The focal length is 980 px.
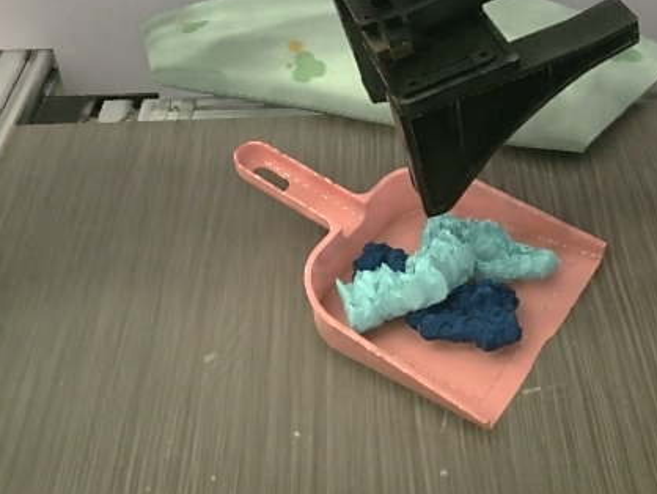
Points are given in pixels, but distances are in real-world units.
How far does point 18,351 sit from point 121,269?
0.252 feet

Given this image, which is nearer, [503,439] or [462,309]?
[503,439]

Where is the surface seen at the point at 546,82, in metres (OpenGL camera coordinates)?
(0.088, 0.066, -0.395)

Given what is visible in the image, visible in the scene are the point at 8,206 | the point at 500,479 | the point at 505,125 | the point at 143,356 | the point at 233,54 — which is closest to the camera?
the point at 505,125

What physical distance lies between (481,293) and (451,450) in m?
0.09

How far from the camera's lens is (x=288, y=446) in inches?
18.82

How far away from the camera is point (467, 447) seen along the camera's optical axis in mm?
471

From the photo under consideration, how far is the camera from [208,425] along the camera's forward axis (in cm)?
49.0

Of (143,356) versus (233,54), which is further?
(233,54)

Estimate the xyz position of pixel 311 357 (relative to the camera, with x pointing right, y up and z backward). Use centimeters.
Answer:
(-0.9, -5.8, -51.8)

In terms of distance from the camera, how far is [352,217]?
21.97 inches

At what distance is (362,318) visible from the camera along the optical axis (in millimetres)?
506

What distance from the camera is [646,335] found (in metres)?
0.51

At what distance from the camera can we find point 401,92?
383 millimetres

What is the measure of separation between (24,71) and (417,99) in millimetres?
471

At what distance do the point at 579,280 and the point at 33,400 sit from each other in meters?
0.30

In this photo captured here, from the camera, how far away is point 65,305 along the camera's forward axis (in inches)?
21.94
